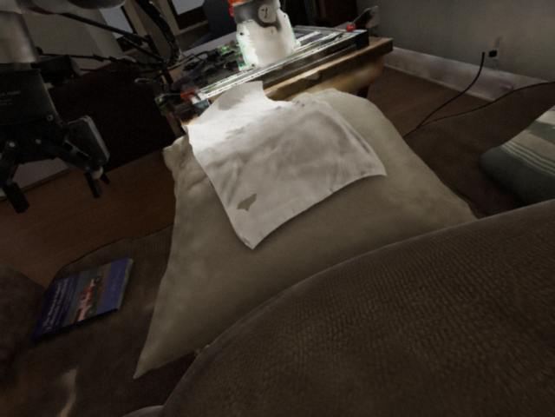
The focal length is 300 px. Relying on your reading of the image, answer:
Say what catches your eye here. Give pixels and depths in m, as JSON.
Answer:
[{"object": "white towel", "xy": [316, 160], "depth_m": 0.374}, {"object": "blue guidebook", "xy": [63, 305], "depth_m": 0.742}]

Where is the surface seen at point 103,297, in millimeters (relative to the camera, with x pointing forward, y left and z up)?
(719, 416, -213)

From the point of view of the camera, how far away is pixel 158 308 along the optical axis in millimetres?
356

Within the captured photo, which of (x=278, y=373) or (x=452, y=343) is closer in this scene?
(x=452, y=343)

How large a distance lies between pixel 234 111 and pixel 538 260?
49.9 centimetres

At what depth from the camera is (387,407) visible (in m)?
0.13

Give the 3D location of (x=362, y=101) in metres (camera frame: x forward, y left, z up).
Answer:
(0.526, -0.148, 0.188)

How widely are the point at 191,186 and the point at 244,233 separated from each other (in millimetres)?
142

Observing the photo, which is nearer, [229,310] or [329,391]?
[329,391]

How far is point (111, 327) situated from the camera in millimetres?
644

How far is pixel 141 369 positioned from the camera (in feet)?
1.12

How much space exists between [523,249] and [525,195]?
1.674 feet

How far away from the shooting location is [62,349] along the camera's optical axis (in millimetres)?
639

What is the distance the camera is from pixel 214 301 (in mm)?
338

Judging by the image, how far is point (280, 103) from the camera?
1.753 ft

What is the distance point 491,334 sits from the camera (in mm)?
144

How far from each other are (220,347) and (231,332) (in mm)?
18

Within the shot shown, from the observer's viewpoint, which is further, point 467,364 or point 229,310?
point 229,310
